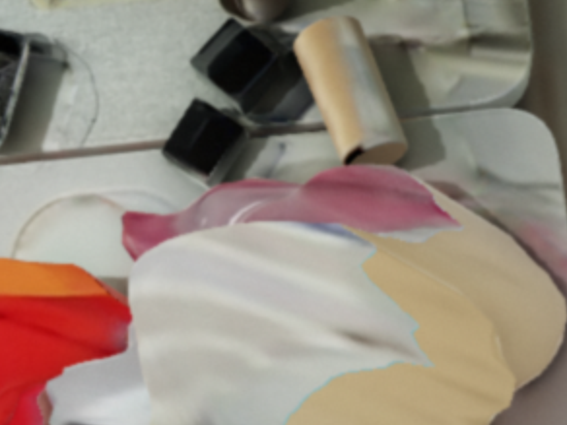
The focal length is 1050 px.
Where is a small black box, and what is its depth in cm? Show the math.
Position in the image: (233, 72)
Edge pixels: (208, 40), (266, 91)
Apparent size = sqrt((266 - 208)^2 + (91 - 40)^2) = 77 px
True size ≈ 5.6 cm
Distance from the camera = focal length * true size / apparent size = 1050 * 5.6 / 77 = 76.4 cm
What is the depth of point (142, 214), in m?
0.706
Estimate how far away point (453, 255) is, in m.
0.654
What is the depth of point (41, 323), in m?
0.670
